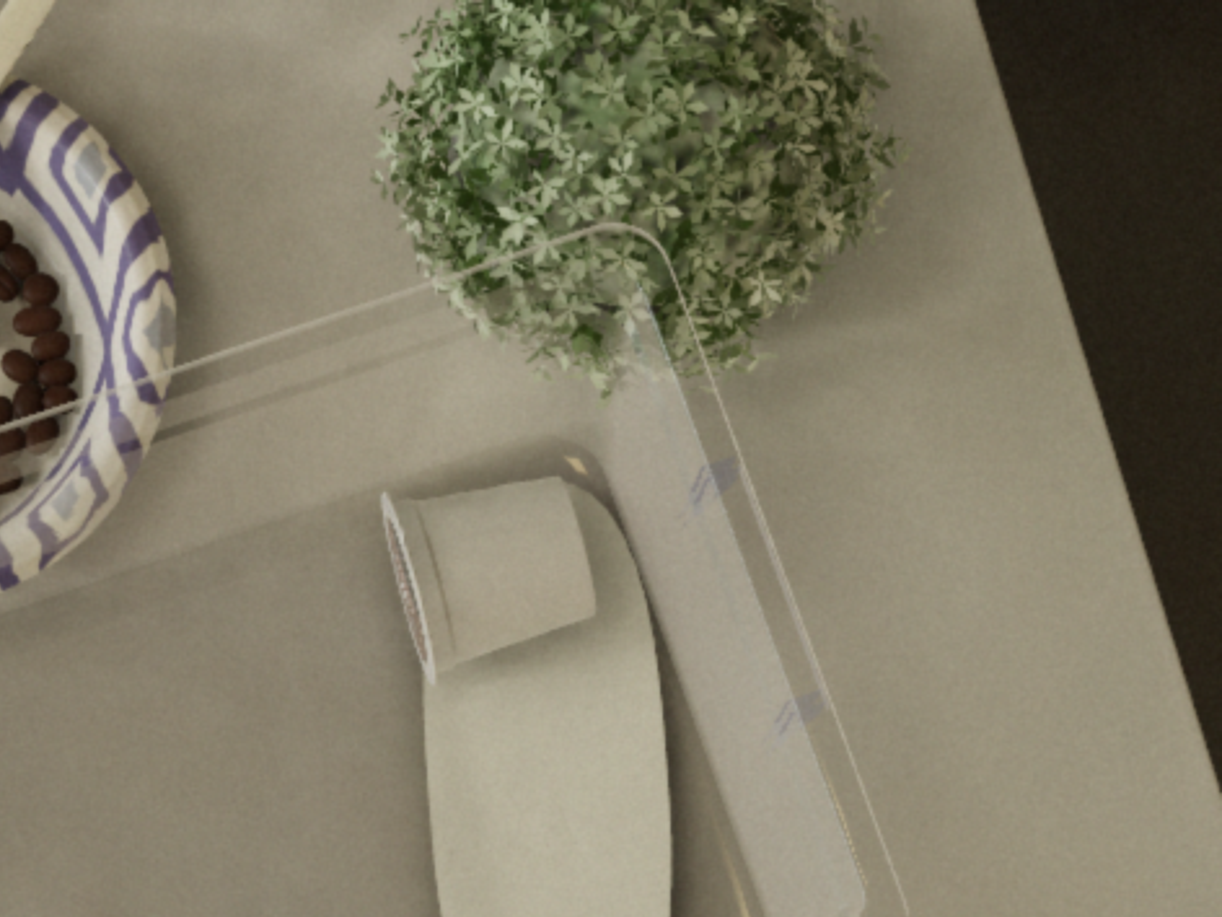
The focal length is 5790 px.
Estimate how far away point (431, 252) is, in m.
1.45
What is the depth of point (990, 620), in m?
1.50
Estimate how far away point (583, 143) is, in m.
1.42
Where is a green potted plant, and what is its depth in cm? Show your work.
Position in the image: (614, 81)
Opposite edges: (393, 192), (889, 192)
Apparent span = 889 − 393 = 496 px
True span ≈ 12.6 cm
Depth = focal length × true span ÷ apparent span = 5790 × 12.6 ÷ 496 = 147.1 cm
